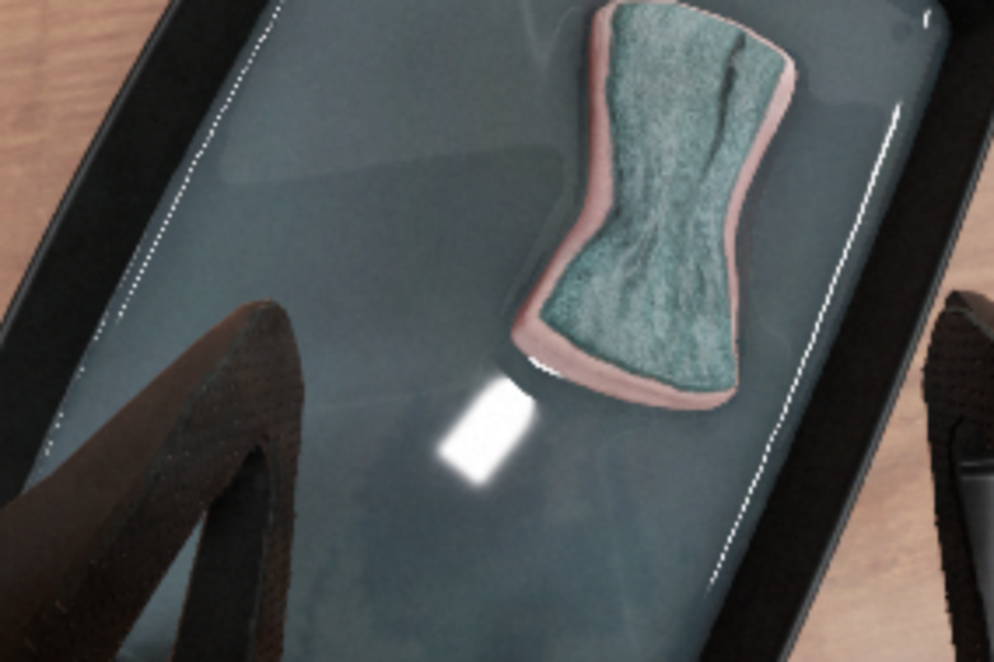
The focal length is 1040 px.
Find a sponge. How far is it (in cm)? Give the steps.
Location: (614, 274)
Edge pixels: (613, 395), (714, 14)
Apparent span = √((714 − 613)² + (395 − 14)²) = 394 px
Physical span ≈ 9.2 cm
Depth = focal length × physical span / apparent span = 1040 × 9.2 / 394 = 24.3 cm
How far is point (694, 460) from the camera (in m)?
0.25
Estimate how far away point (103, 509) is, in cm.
6.6
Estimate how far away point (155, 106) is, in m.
0.22
